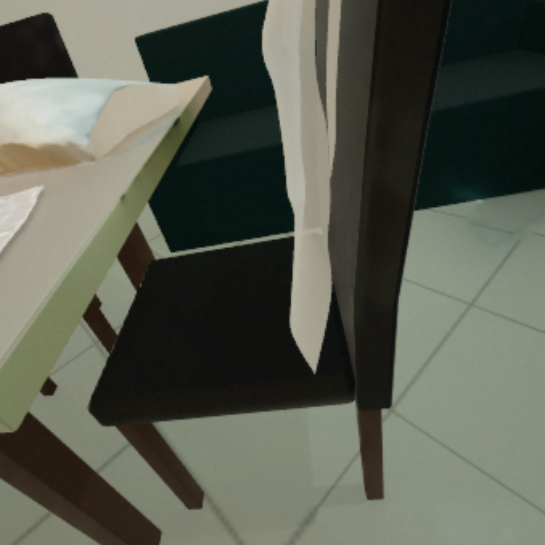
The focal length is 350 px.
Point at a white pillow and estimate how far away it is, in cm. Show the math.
Position in the image: (95, 106)
Endpoints: (21, 80), (33, 167)
Size in the image = √((33 - 21)² + (167 - 80)²) = 88 px
Physical size ≈ 11.6 cm
Distance from the camera = focal length · physical size / size in the image = 350 · 11.6 / 88 = 46.1 cm
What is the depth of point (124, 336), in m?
0.653
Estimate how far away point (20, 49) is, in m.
0.980
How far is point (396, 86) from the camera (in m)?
0.265
